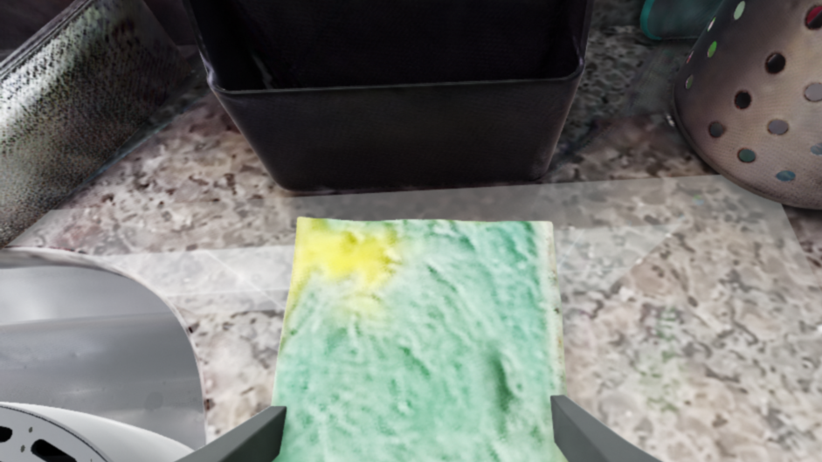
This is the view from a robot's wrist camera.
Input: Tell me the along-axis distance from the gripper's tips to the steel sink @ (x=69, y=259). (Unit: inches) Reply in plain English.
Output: Around 2.2 inches forward.
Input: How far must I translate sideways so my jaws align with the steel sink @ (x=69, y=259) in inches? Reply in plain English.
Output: Just about 5.5 inches to the left.
